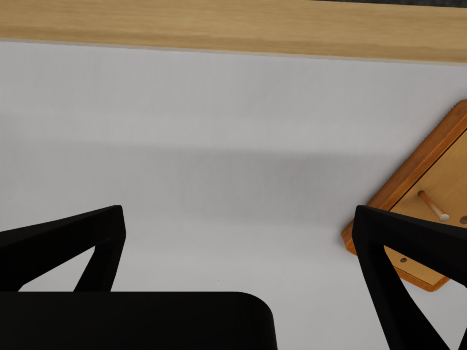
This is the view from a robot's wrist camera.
Q: To have my jaws aim straight at the surface at (370, 83), which way in my camera view: up or down? Return JSON.
A: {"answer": "up"}
Q: Measure the gap from the fingertips to the metal peg seen at (441, 217). Answer in inches. Return JSON.
A: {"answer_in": 8.3}
Q: am I lined up on the surface at (226, 193) to within 1 in
Return JSON.
A: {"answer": false}
Q: In the left-right direction, how far is the surface at (23, 202) from the fingers? Answer in inches. Return JSON. Count right as positive.
A: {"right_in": -8.6}
Q: Does the TCP fall short of the surface at (226, 193) after 10 in along its heading? Return JSON.
A: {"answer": false}
